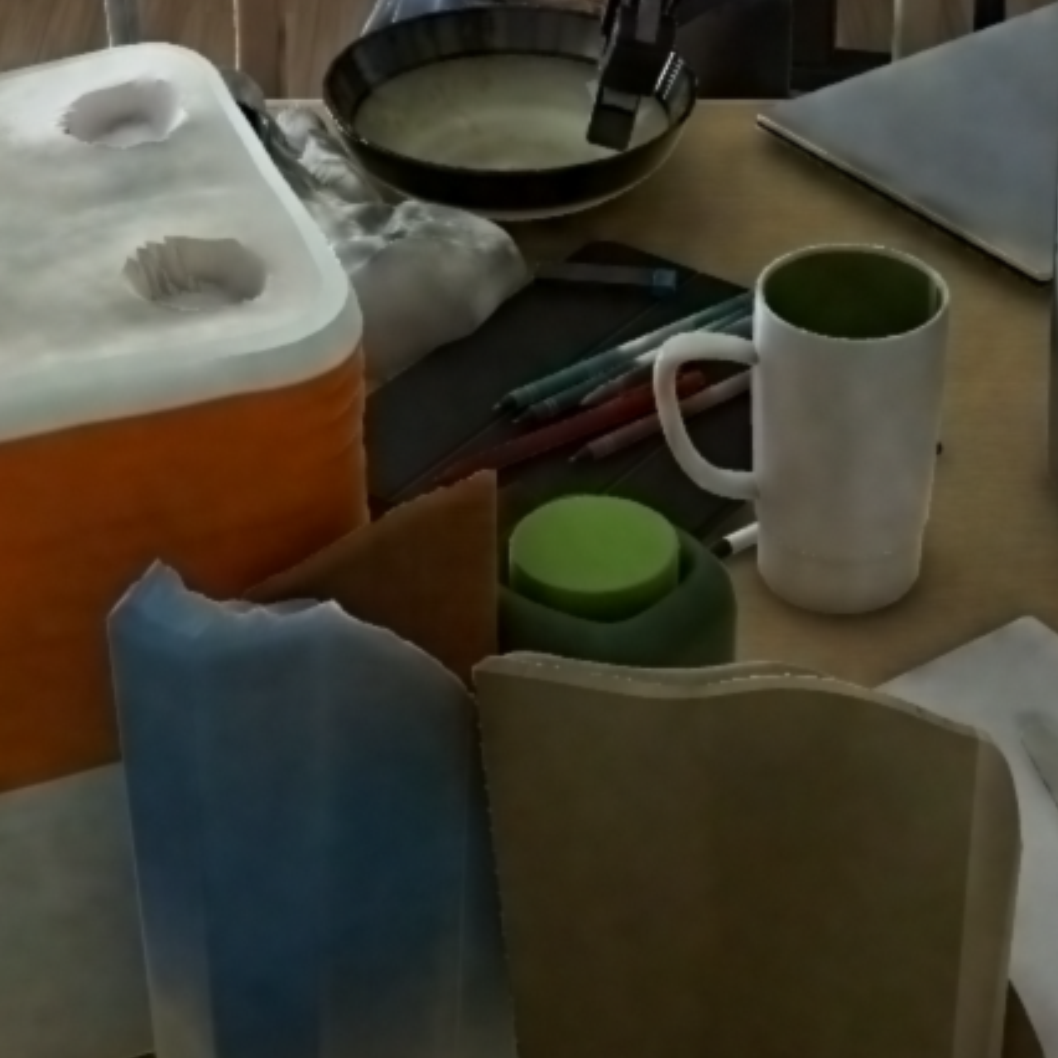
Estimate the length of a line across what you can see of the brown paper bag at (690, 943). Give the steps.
True size ≈ 17.1 cm
Opposite edges: (506, 962), (1015, 910)
Apparent size = √((1015 - 506)² + (962 - 910)²) = 512 px
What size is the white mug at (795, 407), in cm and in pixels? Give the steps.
True size ≈ 15.6 cm
Opposite edges: (775, 593), (813, 246)
Apparent size = √((813 - 775)² + (593 - 246)²) = 349 px
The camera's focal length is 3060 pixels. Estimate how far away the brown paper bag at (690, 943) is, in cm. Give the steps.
Depth = focal length × true size / apparent size = 3060 × 17.1 / 512 = 102.2 cm
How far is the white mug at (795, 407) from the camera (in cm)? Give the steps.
Depth = focal length × true size / apparent size = 3060 × 15.6 / 349 = 136.8 cm
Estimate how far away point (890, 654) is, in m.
1.34
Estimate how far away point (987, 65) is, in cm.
179.1
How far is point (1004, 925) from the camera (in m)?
1.03
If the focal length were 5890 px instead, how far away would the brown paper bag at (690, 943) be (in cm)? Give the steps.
Depth = focal length × true size / apparent size = 5890 × 17.1 / 512 = 196.7 cm
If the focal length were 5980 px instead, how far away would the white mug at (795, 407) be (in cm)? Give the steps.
Depth = focal length × true size / apparent size = 5980 × 15.6 / 349 = 267.3 cm
